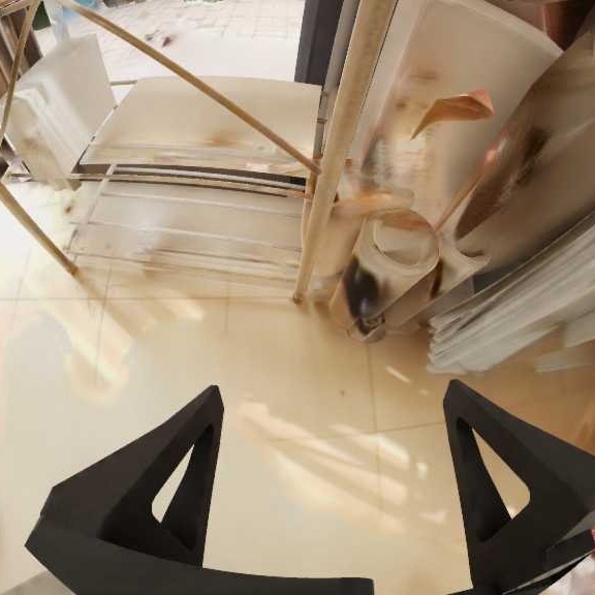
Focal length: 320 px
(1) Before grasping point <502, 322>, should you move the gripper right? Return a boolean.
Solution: true
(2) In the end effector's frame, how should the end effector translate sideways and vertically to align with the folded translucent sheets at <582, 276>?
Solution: 30.0 cm right, then 2.7 cm down
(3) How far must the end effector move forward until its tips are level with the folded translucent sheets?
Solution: about 17.9 cm
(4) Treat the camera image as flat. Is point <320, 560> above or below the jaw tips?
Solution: below
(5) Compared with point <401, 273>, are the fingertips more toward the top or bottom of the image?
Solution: bottom
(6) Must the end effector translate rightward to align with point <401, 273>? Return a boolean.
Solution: true
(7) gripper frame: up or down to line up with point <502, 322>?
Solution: down
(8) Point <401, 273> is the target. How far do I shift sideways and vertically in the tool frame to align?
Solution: 10.2 cm right, then 8.2 cm down
